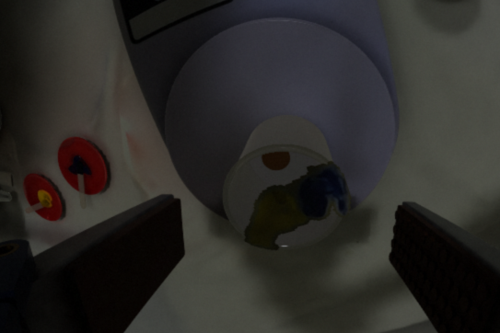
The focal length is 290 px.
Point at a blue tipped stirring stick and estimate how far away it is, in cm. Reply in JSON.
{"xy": [83, 201], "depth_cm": 23.4}
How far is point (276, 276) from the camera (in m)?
0.295
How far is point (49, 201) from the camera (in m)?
0.243
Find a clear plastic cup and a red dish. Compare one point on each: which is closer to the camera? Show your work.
Clear plastic cup: at (288, 203), depth ≈ 12.8 cm
Red dish: at (75, 150), depth ≈ 21.2 cm
Compare the depths: 12.8 < 21.2
Closer: clear plastic cup
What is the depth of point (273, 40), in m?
0.136
